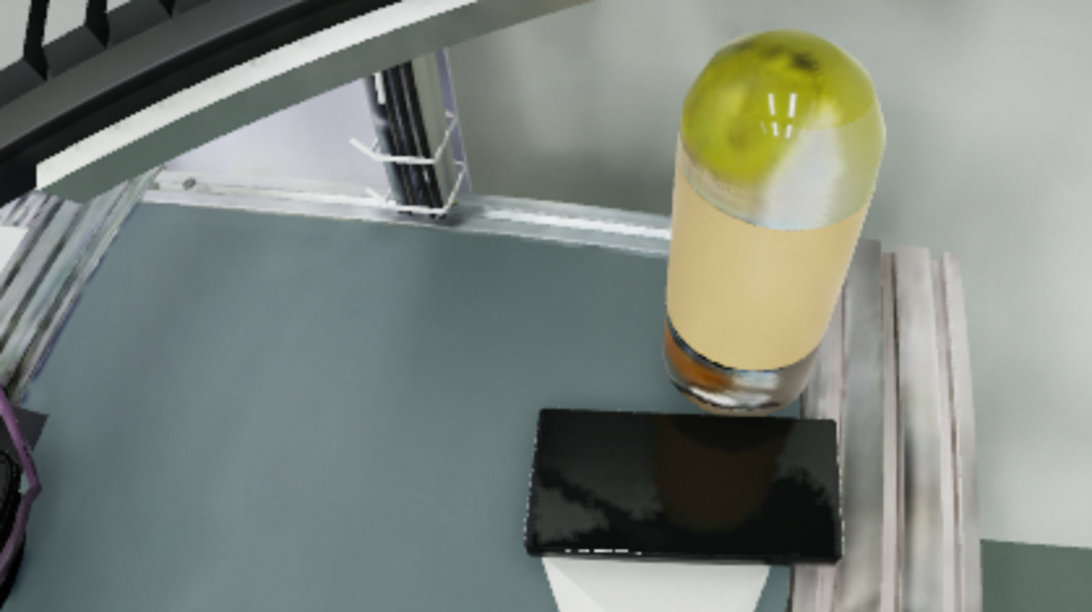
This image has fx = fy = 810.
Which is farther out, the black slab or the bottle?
black slab
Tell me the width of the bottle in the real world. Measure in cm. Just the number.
7.0
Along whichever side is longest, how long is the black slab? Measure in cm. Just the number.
13.7
